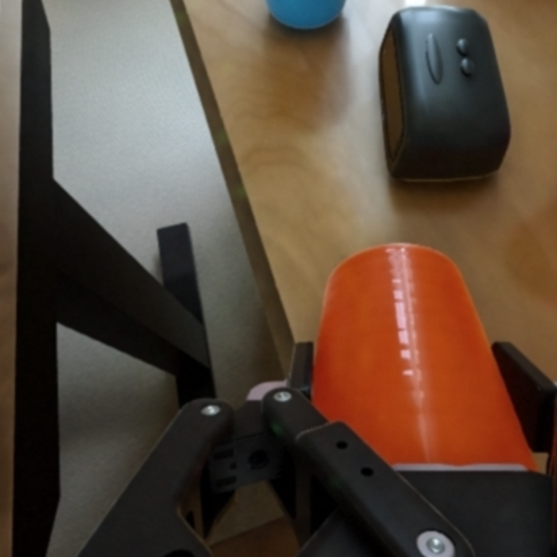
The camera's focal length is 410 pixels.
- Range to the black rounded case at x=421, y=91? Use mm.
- 206 mm
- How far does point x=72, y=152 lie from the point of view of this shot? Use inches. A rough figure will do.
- 50 in
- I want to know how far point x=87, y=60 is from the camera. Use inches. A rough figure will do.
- 56 in
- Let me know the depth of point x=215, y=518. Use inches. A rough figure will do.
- 4 in
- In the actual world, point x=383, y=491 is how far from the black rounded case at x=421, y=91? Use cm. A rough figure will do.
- 20 cm
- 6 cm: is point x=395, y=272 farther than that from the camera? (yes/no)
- yes
